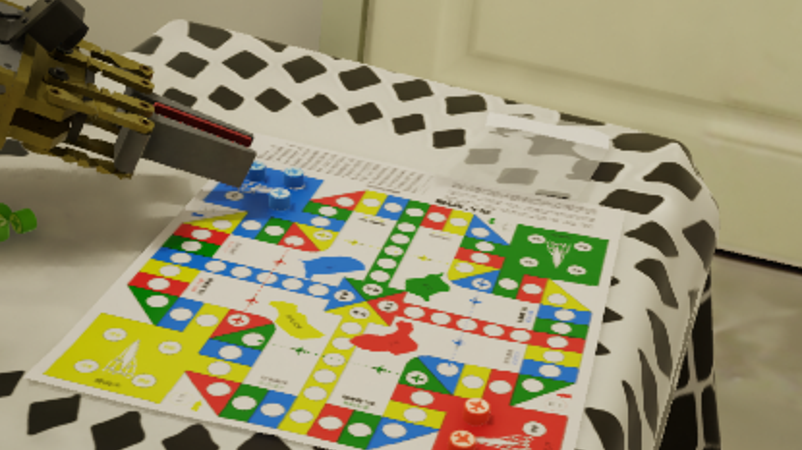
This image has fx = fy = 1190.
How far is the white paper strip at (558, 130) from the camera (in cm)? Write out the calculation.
Real size: about 8.3 cm
Edge pixels: (487, 117), (608, 140)
Size in the image = sqrt((608 - 487)^2 + (140 - 117)^2) = 123 px
Depth = focal length * real size / size in the image = 1190 * 8.3 / 123 = 80.3 cm
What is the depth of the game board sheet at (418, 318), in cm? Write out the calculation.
Real size: about 23.8 cm
Edge pixels: (139, 256), (592, 357)
Size in the image = sqrt((592 - 139)^2 + (357 - 256)^2) = 464 px
Depth = focal length * real size / size in the image = 1190 * 23.8 / 464 = 61.0 cm
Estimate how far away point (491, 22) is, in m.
1.662
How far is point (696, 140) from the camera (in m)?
1.684
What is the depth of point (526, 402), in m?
0.550
